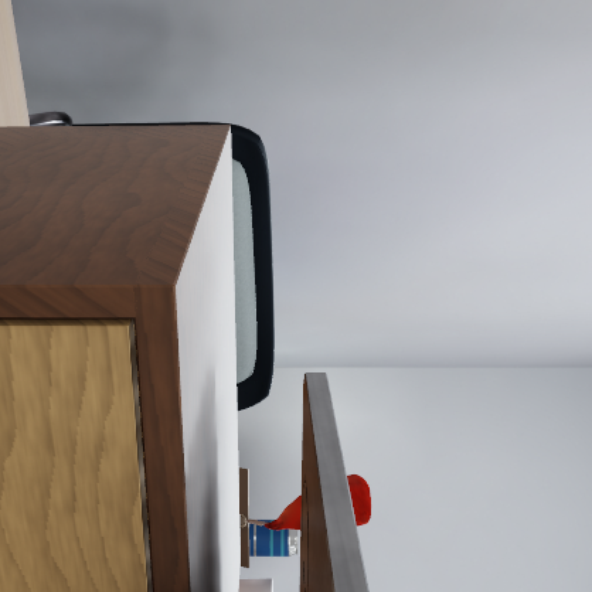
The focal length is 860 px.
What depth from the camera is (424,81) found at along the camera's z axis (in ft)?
3.692

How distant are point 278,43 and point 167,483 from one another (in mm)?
962

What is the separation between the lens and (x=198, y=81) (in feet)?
3.660

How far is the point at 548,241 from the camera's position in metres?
1.756

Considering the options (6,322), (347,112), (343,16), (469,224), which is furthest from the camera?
(469,224)

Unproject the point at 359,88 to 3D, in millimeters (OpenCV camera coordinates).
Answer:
(81, -269, 1140)

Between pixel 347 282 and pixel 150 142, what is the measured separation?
71.65 inches

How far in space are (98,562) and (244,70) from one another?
1.013 metres

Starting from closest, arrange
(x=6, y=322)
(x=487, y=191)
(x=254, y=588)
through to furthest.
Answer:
(x=6, y=322) → (x=254, y=588) → (x=487, y=191)

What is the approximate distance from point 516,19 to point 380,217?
64.6 cm

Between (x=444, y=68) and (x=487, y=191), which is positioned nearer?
(x=444, y=68)

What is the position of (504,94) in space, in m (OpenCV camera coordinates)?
(0.274, -0.265, 1.161)

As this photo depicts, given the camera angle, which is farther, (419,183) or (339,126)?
(419,183)

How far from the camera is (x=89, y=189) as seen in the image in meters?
0.172

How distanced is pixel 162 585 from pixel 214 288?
7.1 cm

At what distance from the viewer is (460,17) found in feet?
3.242

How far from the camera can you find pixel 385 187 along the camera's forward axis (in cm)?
147.1

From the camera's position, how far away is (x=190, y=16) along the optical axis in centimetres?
97.5

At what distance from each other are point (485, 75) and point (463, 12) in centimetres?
15.1

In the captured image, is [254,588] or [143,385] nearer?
[143,385]

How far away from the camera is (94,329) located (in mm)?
117

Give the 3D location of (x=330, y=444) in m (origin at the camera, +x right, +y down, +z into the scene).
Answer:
(0.006, 0.027, 0.157)

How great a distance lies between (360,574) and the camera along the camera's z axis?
11.9 cm
